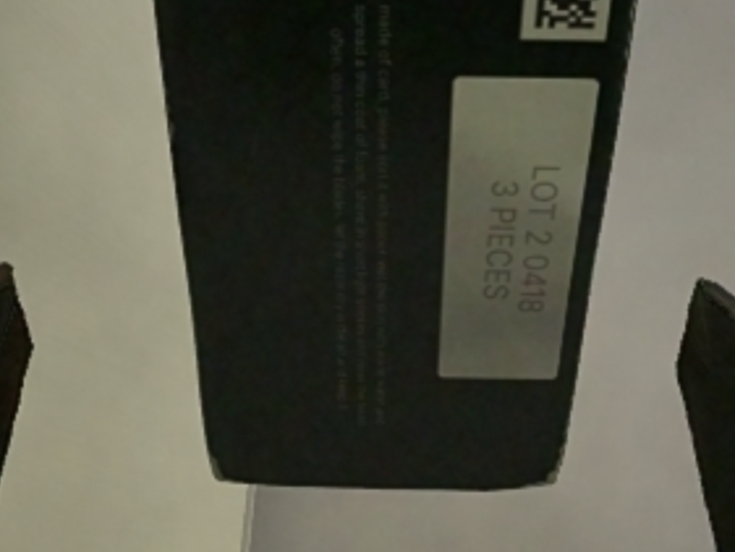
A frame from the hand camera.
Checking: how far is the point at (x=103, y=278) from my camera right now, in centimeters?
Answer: 51.5 cm
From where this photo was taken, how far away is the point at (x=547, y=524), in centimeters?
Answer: 67.6 cm
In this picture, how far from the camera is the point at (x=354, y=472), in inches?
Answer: 7.0 in
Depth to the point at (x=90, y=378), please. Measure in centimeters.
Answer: 50.4 cm
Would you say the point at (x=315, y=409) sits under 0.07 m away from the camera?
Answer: No
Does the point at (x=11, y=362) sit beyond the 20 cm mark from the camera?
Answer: No
